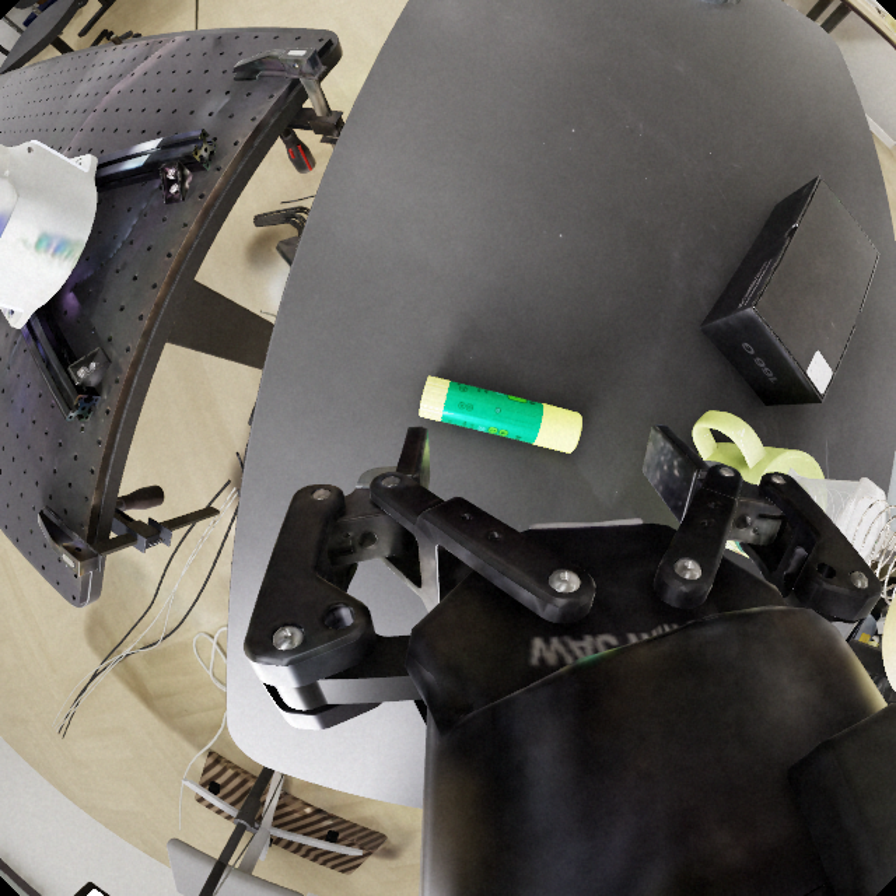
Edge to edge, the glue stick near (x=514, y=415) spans three centimetres.
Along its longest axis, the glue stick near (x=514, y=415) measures eight centimetres.
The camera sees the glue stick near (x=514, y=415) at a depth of twenty-nine centimetres.
